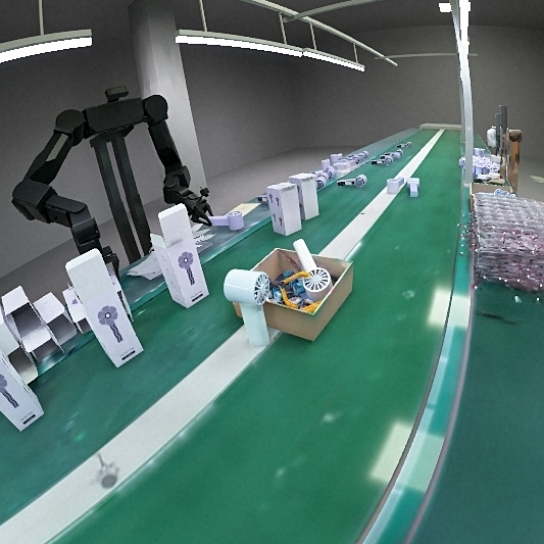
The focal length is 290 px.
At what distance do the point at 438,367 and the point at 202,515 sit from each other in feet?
1.352

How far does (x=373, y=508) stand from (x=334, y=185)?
1.444 metres

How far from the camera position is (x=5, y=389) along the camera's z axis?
0.346 meters

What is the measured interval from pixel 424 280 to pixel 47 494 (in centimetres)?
86.4

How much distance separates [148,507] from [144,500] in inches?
0.52

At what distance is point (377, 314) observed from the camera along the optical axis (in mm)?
568

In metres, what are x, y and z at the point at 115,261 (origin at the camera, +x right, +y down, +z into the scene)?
(-0.429, -0.024, 0.728)

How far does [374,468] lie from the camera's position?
0.304 m

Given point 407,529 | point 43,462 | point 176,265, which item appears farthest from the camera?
point 176,265

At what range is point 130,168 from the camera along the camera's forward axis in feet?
3.911

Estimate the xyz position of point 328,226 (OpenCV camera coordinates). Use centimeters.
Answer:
(19.7, -16.0, 100.5)

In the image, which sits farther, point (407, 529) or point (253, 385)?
point (253, 385)

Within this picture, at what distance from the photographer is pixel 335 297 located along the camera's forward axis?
1.879ft

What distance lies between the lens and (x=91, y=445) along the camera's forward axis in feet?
1.195

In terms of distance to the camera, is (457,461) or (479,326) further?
(479,326)

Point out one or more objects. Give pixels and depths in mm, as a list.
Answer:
- brown box (303, 323): 518 mm
- white carton (290, 210): 957 mm
- light blue fan (250, 300): 462 mm

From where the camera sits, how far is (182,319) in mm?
654

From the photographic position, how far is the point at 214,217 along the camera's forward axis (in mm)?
1104
